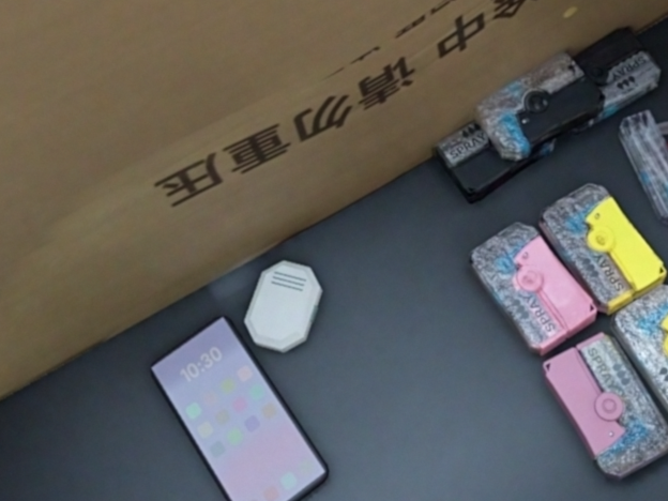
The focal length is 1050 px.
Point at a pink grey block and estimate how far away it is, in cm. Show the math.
Location: (511, 254)
Endpoints: (496, 235), (568, 337)
Size in the image = sqrt((568 - 496)**2 + (337 - 235)**2) = 125 px
Actual size ~ 9.2 cm
Depth = focal length * actual size / size in the image = 1050 * 9.2 / 125 = 77.3 cm
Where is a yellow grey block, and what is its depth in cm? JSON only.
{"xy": [657, 336], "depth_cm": 75.6}
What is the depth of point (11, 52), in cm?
50.5
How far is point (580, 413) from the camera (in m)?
0.735
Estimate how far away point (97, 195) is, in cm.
64.6
